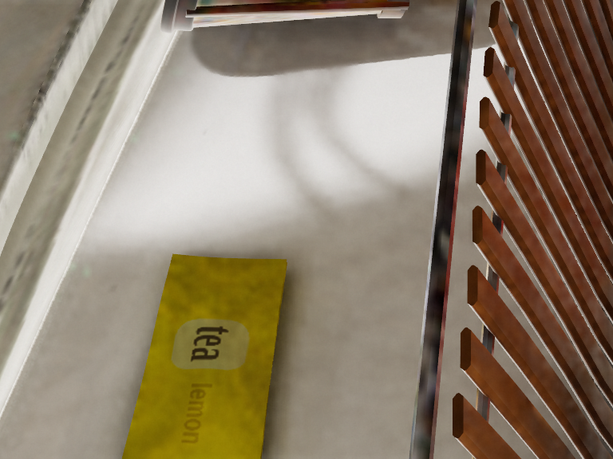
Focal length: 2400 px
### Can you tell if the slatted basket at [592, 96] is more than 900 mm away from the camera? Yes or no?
no

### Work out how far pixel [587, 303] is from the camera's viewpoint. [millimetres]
488

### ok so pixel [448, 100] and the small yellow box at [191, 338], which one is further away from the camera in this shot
small yellow box at [191, 338]

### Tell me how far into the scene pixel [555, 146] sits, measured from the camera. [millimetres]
490

